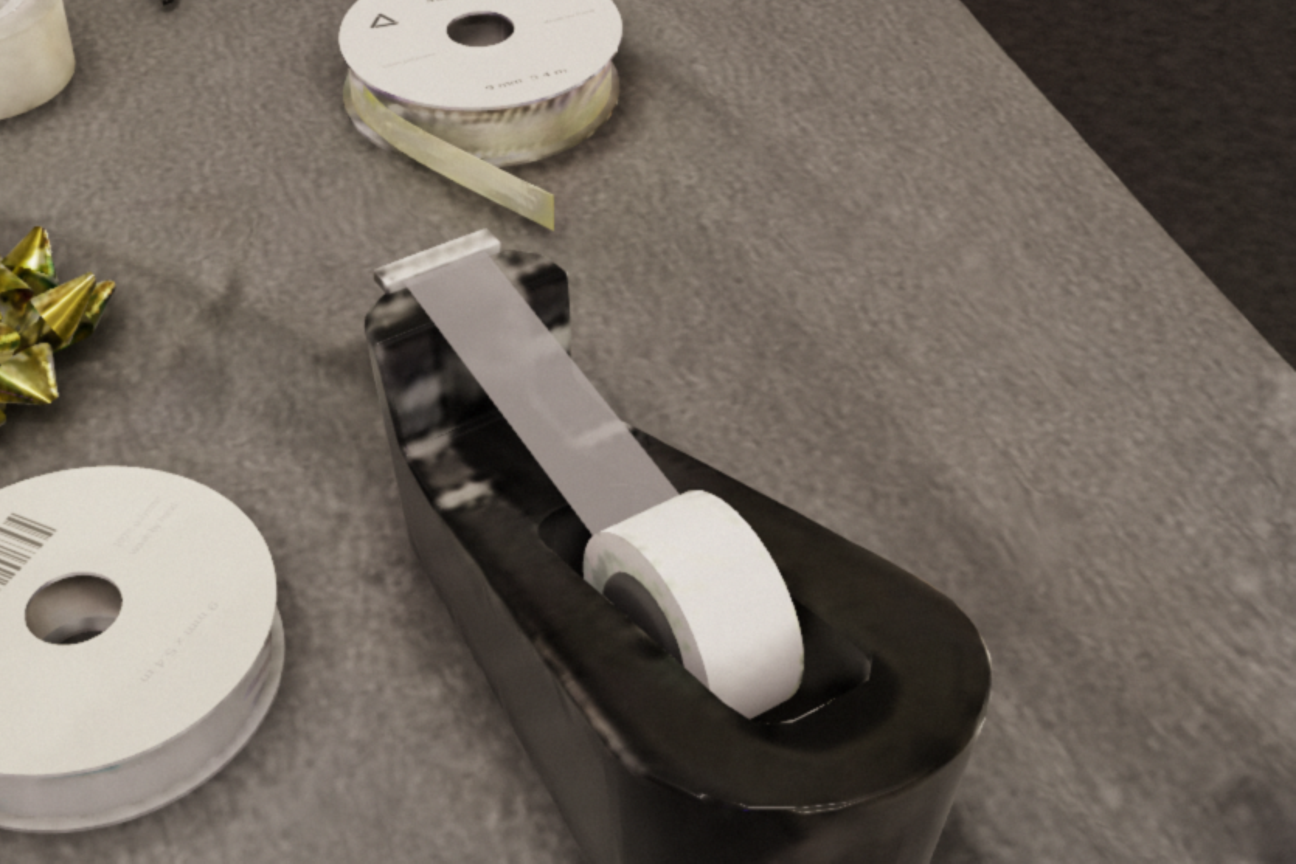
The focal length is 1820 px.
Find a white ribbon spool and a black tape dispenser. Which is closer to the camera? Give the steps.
White ribbon spool: pixel (483, 33), depth: about 54.5 cm
Black tape dispenser: pixel (528, 514), depth: about 35.0 cm
Comparison: 35.0 < 54.5
Answer: black tape dispenser
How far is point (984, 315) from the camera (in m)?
0.459
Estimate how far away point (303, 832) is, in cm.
35.0
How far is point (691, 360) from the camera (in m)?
0.450
